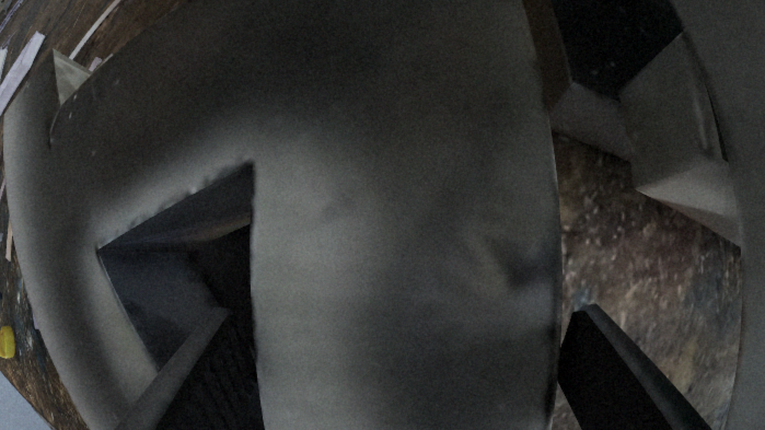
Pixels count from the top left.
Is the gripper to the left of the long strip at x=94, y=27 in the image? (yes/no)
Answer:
No
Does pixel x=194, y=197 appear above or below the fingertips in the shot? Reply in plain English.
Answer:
Pixel x=194, y=197 appears above the fingertips in the shot.
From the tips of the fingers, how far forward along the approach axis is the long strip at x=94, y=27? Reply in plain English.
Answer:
Approx. 0.211 metres.
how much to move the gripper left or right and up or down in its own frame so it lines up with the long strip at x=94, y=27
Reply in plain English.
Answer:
Shift 0.347 metres to the left and 0.176 metres up.
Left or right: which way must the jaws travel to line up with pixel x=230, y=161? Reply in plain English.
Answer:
The answer is left.
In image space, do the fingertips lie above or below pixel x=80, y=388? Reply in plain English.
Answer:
In the picture, the fingertips are above pixel x=80, y=388.
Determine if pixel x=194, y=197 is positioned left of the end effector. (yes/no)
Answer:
Yes
